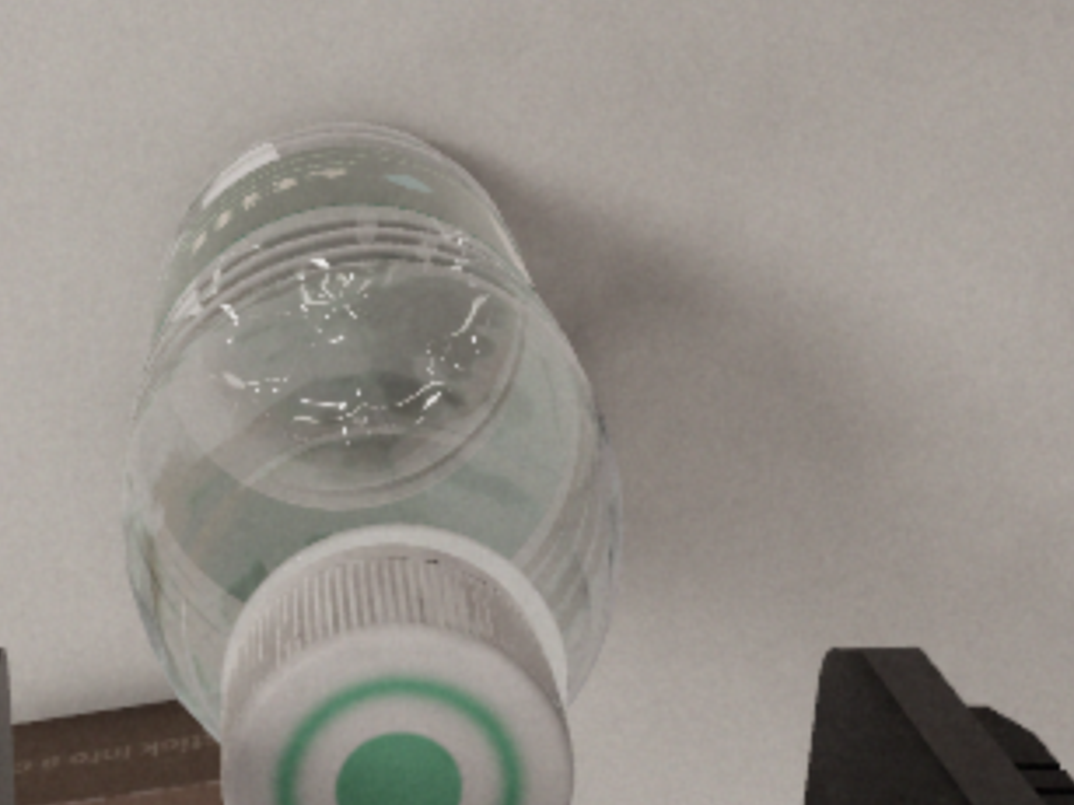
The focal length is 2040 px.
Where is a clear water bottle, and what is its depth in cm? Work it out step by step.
Location: (362, 243)
Edges: (126, 443), (597, 405)
Apparent span = sqrt((597 - 126)^2 + (443 - 405)^2) = 473 px
True span: about 5.1 cm
Depth = focal length * true span / apparent span = 2040 * 5.1 / 473 = 22.0 cm
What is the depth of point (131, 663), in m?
0.363
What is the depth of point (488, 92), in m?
0.325
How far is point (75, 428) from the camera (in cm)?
34.7
